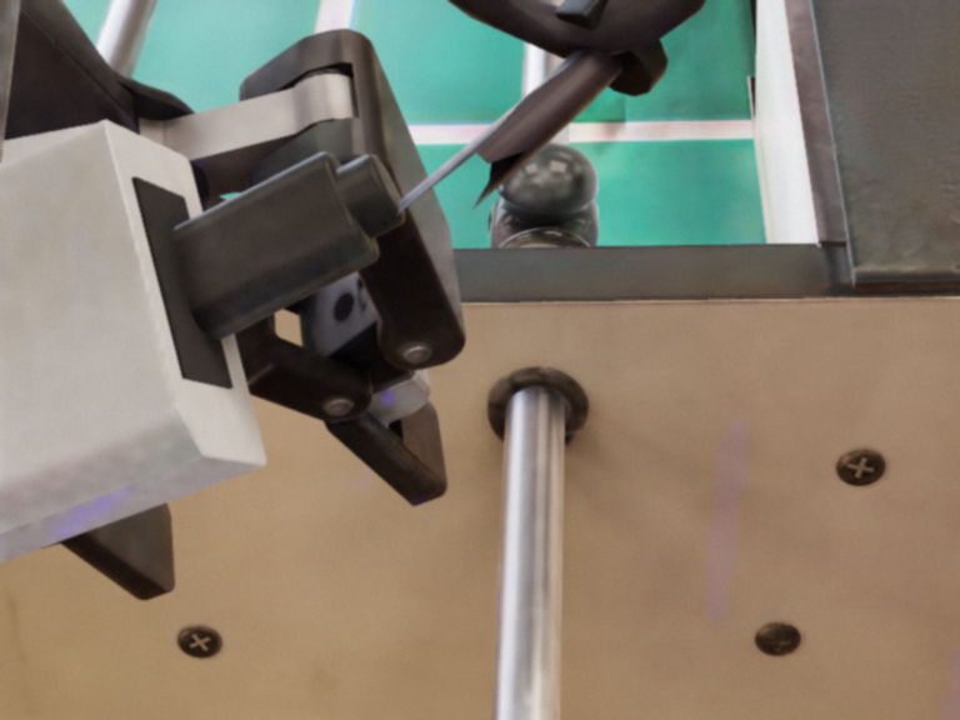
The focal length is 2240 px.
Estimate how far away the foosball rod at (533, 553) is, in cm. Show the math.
True span ≈ 1.6 cm
Endpoints: (498, 552), (562, 555)
Span in pixels = √((562 − 498)² + (555 − 552)²) = 64 px
Distance from the camera = focal length × true span / span in pixels = 2240 × 1.6 / 64 = 56.0 cm
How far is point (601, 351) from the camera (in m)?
0.586
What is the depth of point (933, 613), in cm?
63.6
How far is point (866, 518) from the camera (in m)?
0.616
